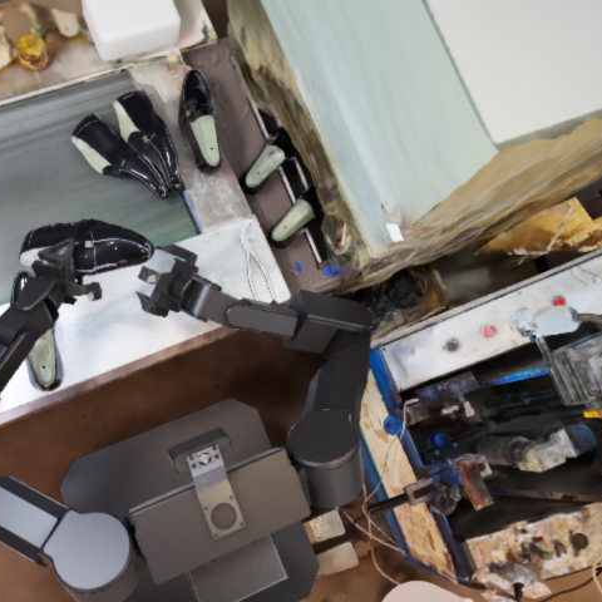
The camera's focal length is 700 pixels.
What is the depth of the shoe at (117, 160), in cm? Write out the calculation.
Physical size ≈ 26.8 cm
Opposite edges: (76, 125), (162, 200)
Size in the image = √((162 - 76)² + (200 - 125)²) = 114 px
Depth = focal length × physical size / size in the image = 700 × 26.8 / 114 = 164.6 cm
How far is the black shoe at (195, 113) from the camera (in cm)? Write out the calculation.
Physical size ≈ 26.8 cm
Opposite edges: (190, 69), (204, 175)
Size in the image = √((204 - 190)² + (175 - 69)²) = 107 px
Depth = focal length × physical size / size in the image = 700 × 26.8 / 107 = 175.3 cm
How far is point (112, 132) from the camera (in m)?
1.639
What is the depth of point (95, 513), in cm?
107.5
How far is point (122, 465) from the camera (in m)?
1.986
